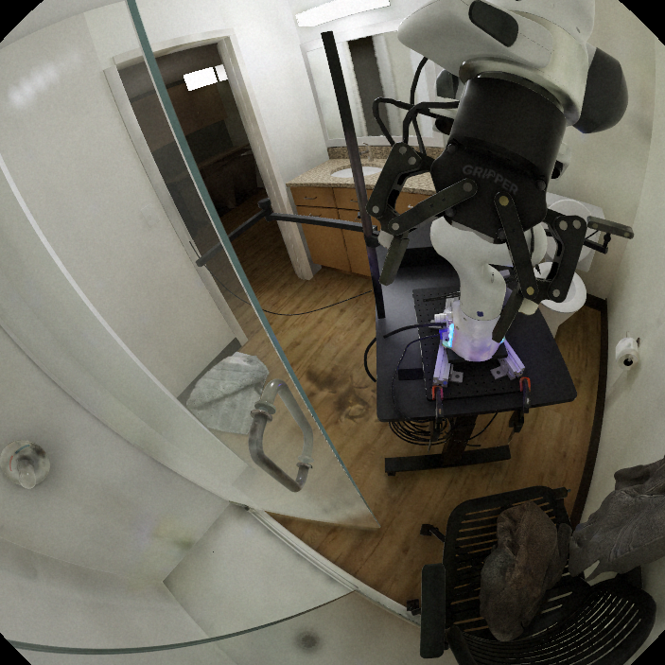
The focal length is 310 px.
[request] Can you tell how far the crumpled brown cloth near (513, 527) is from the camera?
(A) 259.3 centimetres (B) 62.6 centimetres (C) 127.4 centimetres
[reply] (B) 62.6 centimetres
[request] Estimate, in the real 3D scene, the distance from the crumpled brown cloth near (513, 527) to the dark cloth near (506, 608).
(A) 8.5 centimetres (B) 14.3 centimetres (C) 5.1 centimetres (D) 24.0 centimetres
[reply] (D) 24.0 centimetres
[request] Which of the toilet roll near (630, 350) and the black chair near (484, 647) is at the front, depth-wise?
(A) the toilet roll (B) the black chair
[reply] (B) the black chair
